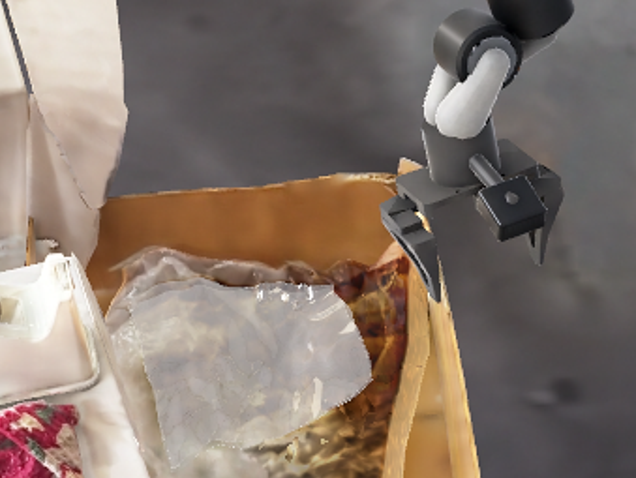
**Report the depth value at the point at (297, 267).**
3.68 m

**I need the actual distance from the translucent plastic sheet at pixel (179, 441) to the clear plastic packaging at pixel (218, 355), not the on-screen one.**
0.09 m

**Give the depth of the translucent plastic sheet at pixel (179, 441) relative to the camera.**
3.56 m

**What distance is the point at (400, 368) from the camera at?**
3.59 m

